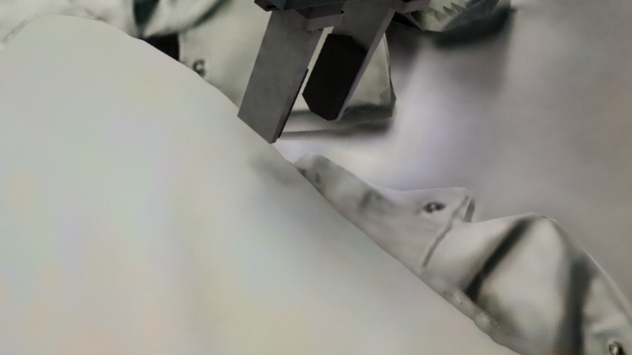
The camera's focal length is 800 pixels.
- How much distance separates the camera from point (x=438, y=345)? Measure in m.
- 0.365 m
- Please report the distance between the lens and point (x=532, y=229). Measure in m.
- 0.419 m
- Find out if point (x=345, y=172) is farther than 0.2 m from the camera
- yes
